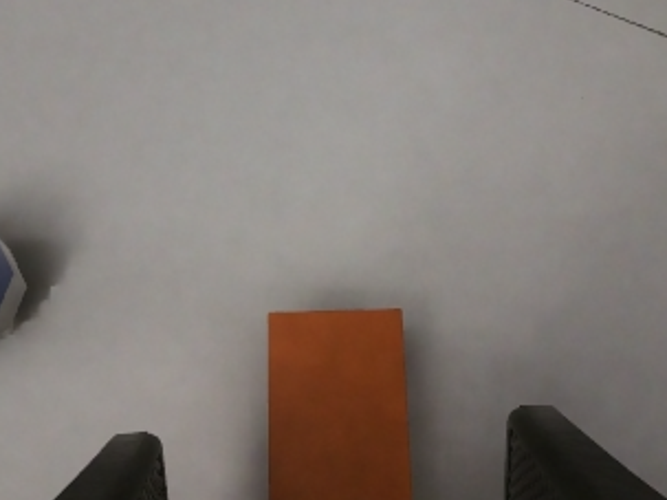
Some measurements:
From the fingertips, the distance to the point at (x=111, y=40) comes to 126 millimetres.
